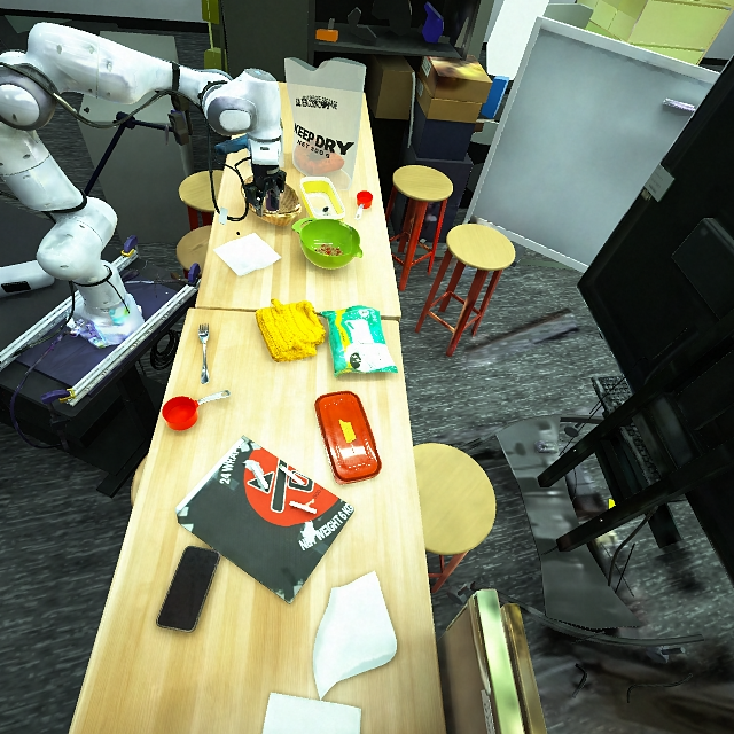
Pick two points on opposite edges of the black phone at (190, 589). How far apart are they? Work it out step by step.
True span ≈ 7.1 cm
Opposite edges: (171, 583), (207, 595)
Span in pixels = √((207 − 171)² + (595 − 583)²) = 38 px
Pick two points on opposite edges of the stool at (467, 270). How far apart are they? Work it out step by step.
True span ≈ 55.4 cm
Opposite edges: (440, 323), (490, 228)
Span in pixels = √((490 − 440)² + (323 − 228)²) = 107 px
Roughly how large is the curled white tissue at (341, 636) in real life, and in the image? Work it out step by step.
True span ≈ 14.4 cm
Opposite edges: (314, 645), (390, 622)
Span in pixels = √((390 − 314)² + (645 − 622)²) = 79 px
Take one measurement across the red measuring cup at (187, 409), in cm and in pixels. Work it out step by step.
True span ≈ 15.2 cm
Opposite edges: (165, 421), (227, 389)
Span in pixels = √((227 − 165)² + (421 − 389)²) = 70 px
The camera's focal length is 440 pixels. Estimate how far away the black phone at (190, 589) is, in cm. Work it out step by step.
Depth = focal length × true span / span in pixels = 440 × 7.1 / 38 = 82.2 cm
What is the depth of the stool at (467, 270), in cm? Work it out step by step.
Depth = focal length × true span / span in pixels = 440 × 55.4 / 107 = 227.8 cm
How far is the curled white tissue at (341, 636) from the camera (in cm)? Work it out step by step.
Depth = focal length × true span / span in pixels = 440 × 14.4 / 79 = 80.2 cm
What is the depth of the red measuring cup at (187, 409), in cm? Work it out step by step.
Depth = focal length × true span / span in pixels = 440 × 15.2 / 70 = 95.5 cm
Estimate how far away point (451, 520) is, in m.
1.275
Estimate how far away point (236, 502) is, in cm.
91.0
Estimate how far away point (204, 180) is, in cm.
214.6
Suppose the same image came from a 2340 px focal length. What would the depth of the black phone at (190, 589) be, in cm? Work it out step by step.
Depth = focal length × true span / span in pixels = 2340 × 7.1 / 38 = 437.2 cm
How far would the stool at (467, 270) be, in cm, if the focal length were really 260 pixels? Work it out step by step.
Depth = focal length × true span / span in pixels = 260 × 55.4 / 107 = 134.6 cm
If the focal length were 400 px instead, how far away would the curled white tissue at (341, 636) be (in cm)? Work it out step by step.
Depth = focal length × true span / span in pixels = 400 × 14.4 / 79 = 72.9 cm
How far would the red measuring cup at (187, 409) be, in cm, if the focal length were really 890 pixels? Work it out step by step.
Depth = focal length × true span / span in pixels = 890 × 15.2 / 70 = 193.3 cm
